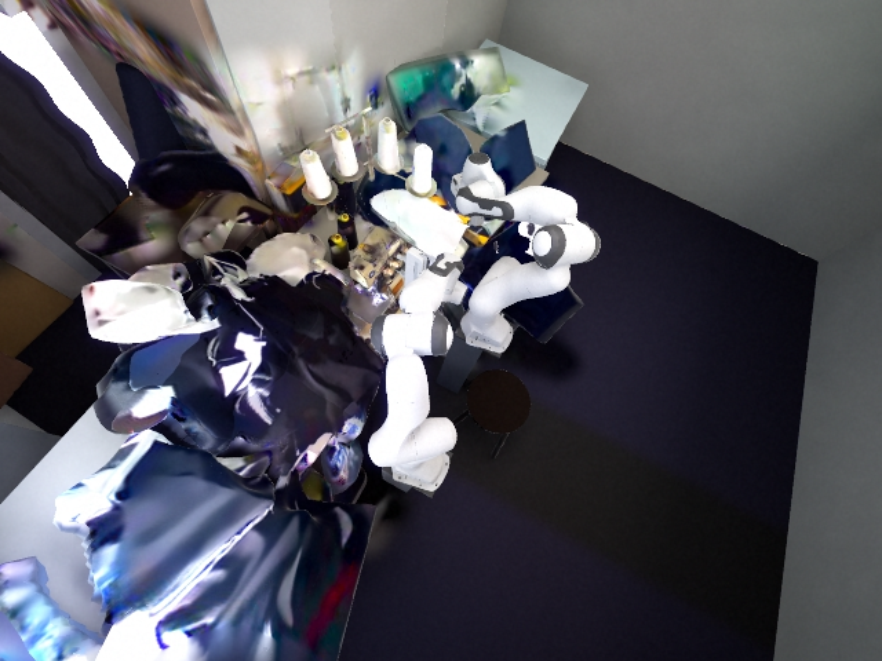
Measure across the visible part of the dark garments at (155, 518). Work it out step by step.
Physical size ≈ 38.8 cm
Endpoints: (110, 459), (196, 571)
Size in pixels = √((196 - 110)² + (571 - 459)²) = 141 px
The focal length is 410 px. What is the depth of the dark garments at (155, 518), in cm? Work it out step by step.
Distance from the camera = focal length · physical size / size in pixels = 410 · 38.8 / 141 = 112.8 cm
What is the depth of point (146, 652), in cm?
100.2
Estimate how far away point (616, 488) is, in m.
2.282
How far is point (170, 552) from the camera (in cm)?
109.6
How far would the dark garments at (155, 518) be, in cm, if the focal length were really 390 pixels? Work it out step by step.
Distance from the camera = focal length · physical size / size in pixels = 390 · 38.8 / 141 = 107.3 cm
